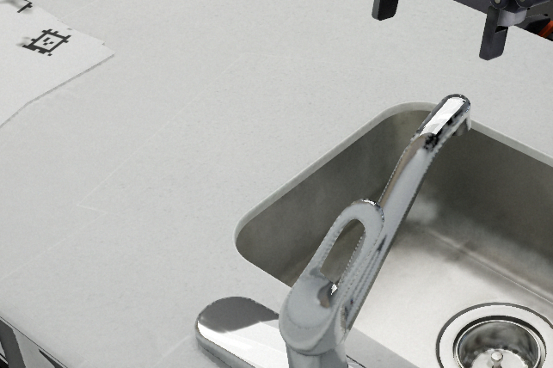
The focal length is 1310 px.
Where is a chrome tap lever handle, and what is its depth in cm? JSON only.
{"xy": [311, 303], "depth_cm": 92.1}
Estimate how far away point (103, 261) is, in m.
1.12
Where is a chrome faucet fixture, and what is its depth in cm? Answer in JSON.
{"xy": [253, 330], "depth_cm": 102.8}
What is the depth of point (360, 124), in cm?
124.6
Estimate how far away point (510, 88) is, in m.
1.27
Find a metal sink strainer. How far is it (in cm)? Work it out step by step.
Pixel: (490, 355)
Opposite edges: (456, 352), (540, 352)
Apparent size = 540 - 456 = 84 px
Physical size: about 7.8 cm
Depth = focal length * physical size / apparent size = 1310 * 7.8 / 84 = 121.6 cm
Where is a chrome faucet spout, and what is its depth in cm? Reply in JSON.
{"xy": [439, 131], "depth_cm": 100.3}
